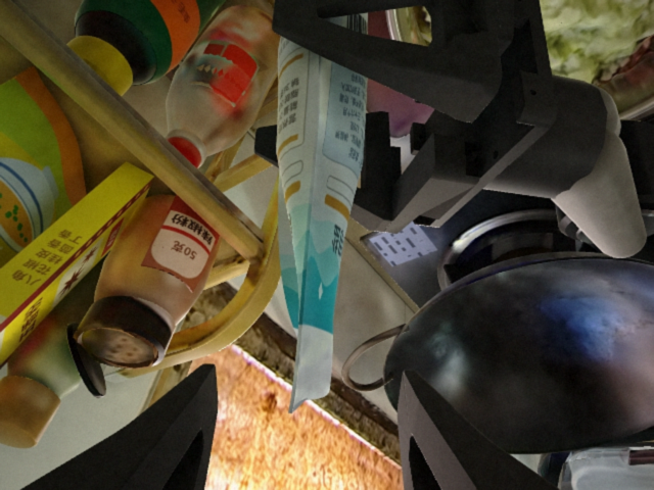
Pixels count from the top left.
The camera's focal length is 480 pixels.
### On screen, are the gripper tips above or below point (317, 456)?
Above

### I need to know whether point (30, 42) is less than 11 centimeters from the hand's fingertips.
No

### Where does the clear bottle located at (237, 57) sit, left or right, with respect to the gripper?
Left

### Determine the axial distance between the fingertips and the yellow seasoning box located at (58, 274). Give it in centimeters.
12.9 centimeters

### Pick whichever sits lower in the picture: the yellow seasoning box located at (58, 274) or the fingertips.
The fingertips

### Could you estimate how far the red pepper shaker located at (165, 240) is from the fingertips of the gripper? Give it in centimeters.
19.2 centimeters

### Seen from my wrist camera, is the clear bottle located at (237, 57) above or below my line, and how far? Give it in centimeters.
Up: 4.4 centimeters

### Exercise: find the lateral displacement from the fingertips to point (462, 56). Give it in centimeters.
Right: 4.9 centimeters

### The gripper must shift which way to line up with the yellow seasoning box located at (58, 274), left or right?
Left

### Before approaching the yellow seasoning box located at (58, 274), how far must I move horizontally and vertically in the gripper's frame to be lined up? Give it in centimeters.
Left: 13.5 centimeters, then down: 4.2 centimeters

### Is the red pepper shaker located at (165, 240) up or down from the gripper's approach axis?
Down

